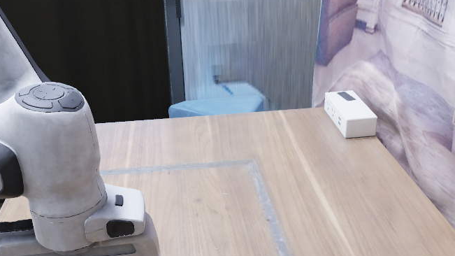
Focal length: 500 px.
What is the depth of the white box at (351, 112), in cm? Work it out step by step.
True size ≈ 7.8 cm
Opposite edges: (335, 125), (365, 103)
Size in pixels = √((365 − 335)² + (125 − 103)²) = 37 px
Depth = focal length × true size ÷ size in pixels = 500 × 7.8 ÷ 37 = 105.4 cm
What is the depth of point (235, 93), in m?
2.361
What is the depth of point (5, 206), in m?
0.896
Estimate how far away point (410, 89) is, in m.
0.907
